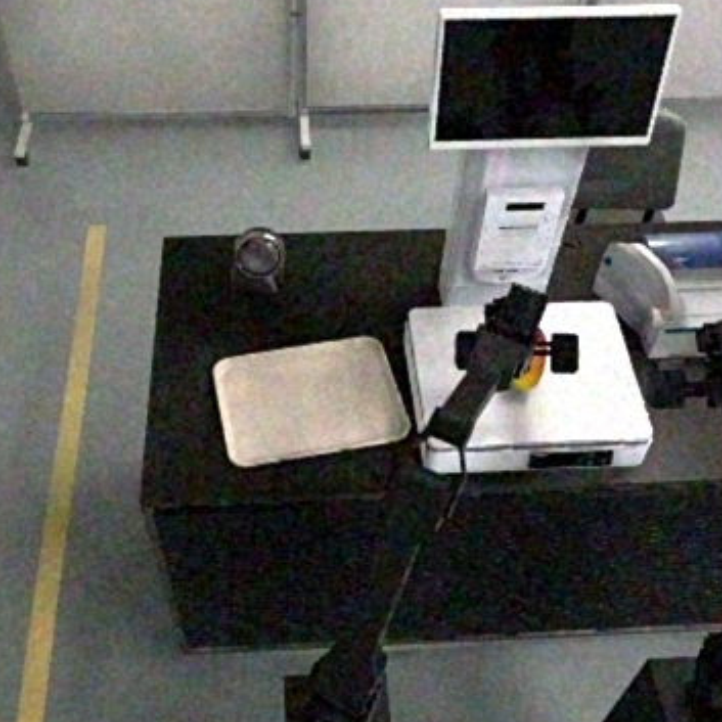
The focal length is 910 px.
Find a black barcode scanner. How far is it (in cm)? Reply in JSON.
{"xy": [268, 248], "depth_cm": 169.2}
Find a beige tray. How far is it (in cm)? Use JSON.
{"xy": [352, 401], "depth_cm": 160.2}
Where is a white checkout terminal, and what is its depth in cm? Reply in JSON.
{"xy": [518, 129], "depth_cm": 140.5}
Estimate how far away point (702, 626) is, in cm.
200.0
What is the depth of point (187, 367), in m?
1.65
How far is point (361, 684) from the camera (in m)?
1.10
